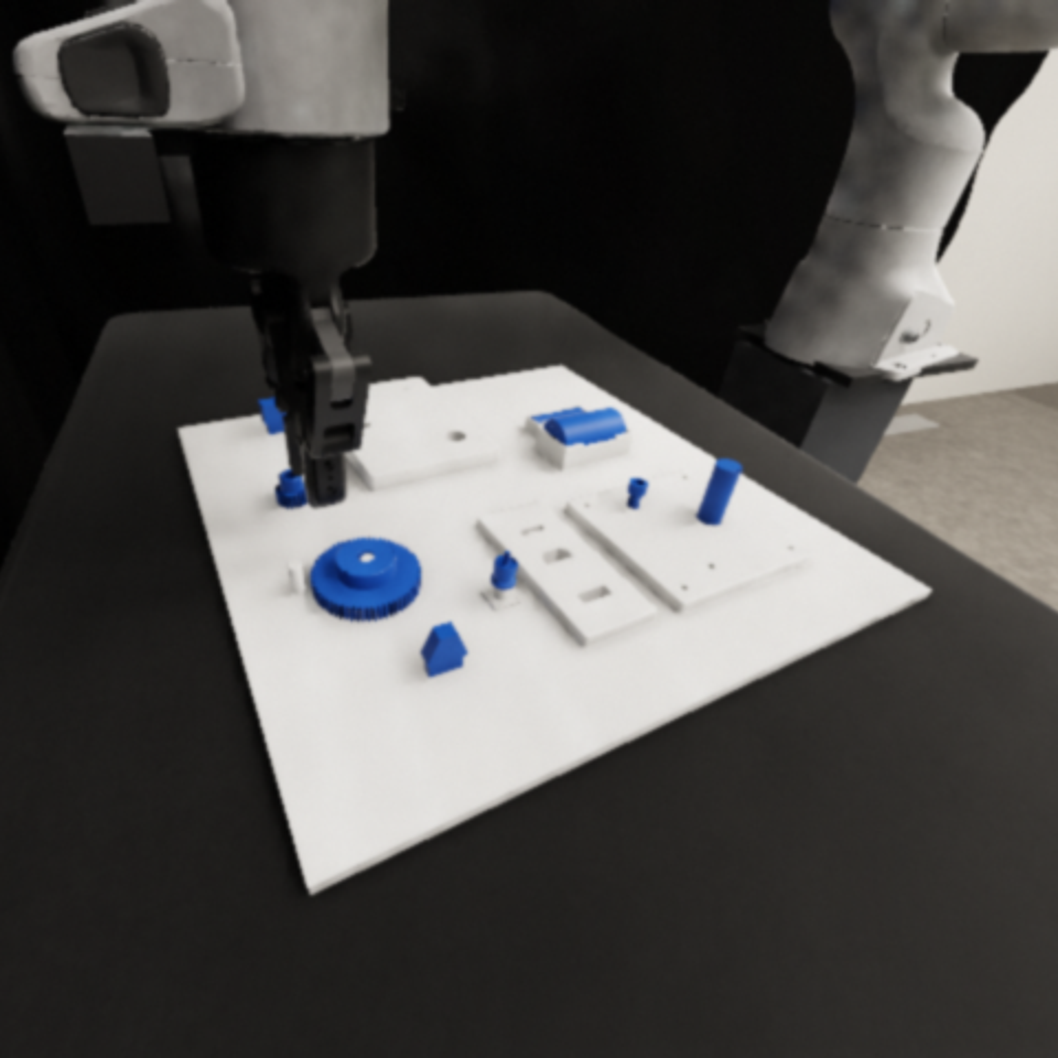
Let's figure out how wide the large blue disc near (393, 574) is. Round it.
6 cm
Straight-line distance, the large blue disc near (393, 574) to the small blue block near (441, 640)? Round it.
7 cm
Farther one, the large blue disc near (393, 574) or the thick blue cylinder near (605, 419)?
the thick blue cylinder
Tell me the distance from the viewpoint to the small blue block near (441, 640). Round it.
27 cm
